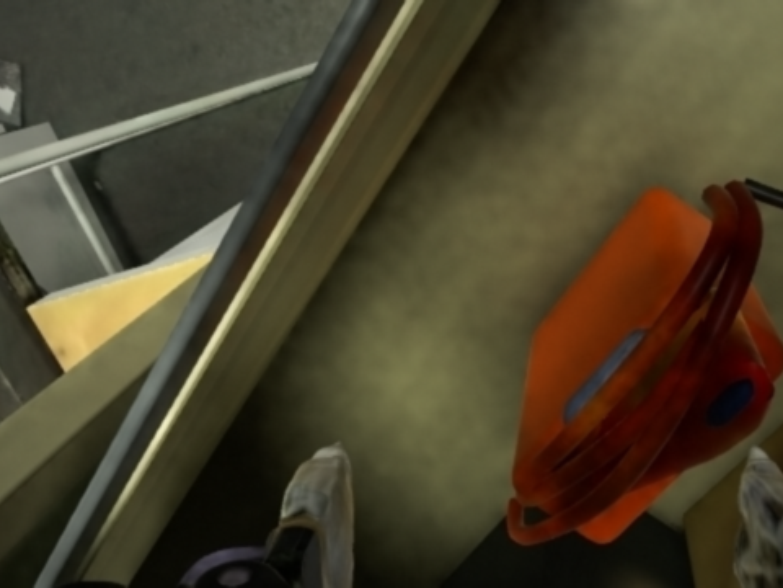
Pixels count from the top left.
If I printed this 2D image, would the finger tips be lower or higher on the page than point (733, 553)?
higher
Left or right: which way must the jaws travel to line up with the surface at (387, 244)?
left
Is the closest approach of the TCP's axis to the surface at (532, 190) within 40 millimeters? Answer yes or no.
no
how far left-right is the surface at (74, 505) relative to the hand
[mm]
186 millimeters to the left
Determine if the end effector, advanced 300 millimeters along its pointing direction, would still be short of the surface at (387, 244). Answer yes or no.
no
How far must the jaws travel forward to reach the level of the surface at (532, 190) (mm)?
roughly 171 millimeters
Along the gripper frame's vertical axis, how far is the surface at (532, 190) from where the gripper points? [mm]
63 millimeters up
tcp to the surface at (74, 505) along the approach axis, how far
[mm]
roughly 128 millimeters
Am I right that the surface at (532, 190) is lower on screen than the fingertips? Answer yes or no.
no
